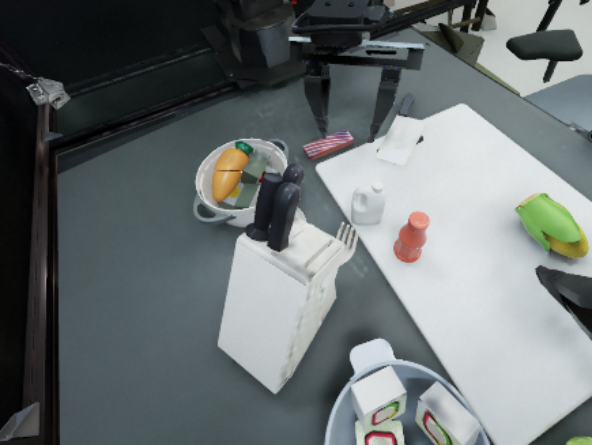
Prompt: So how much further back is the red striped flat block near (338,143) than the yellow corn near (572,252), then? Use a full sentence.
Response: The distance from the camera to the red striped flat block near (338,143) exceeds that to the yellow corn near (572,252) by 132mm.

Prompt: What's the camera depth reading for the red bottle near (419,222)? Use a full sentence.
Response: The photo places the red bottle near (419,222) at a depth of 291mm.

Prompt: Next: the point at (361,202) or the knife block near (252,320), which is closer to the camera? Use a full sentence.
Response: For the point at (361,202) versus the knife block near (252,320), closer to the camera is the knife block near (252,320).

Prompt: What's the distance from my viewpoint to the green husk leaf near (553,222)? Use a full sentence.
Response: The scene depth at the green husk leaf near (553,222) is 307mm.

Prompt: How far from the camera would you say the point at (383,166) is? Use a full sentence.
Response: The camera is separated from the point at (383,166) by 420mm.

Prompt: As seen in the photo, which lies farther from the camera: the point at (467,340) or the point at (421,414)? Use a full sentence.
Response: From the camera's viewpoint, the farther of the point at (467,340) and the point at (421,414) is the point at (467,340).

